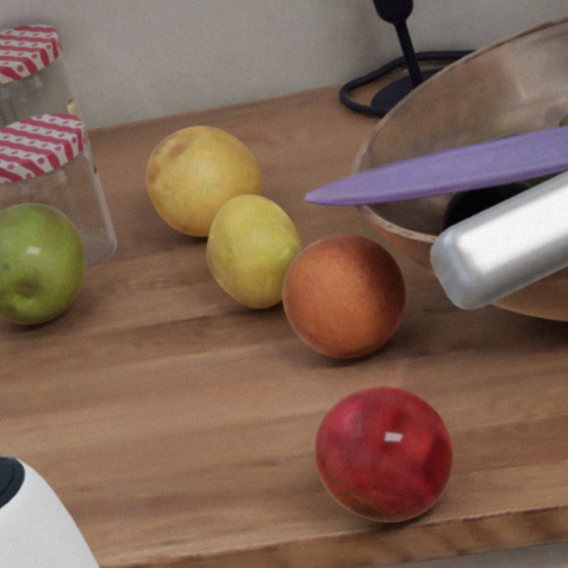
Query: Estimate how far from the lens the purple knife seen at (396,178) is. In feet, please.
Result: 6.7 feet
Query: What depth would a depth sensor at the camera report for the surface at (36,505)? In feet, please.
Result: 4.5 feet
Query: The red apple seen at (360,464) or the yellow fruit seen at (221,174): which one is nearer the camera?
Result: The red apple
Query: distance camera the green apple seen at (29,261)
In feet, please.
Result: 7.3 feet
